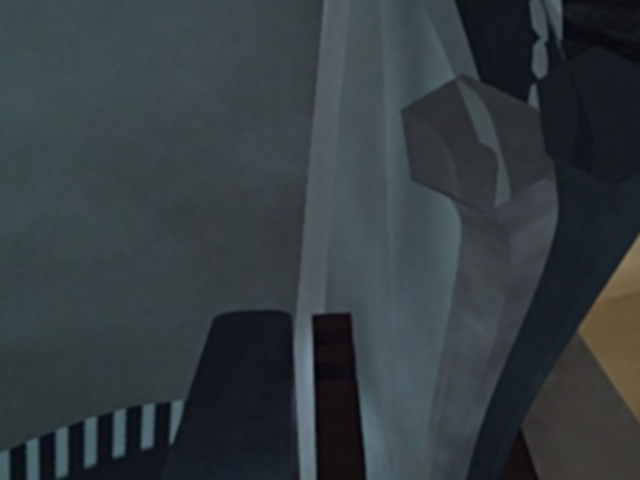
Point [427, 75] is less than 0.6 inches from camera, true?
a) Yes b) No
b

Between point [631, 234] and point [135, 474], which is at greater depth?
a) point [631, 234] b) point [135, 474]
b

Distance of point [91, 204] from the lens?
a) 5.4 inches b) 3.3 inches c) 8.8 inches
b

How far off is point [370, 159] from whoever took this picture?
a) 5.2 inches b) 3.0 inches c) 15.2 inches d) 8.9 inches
b

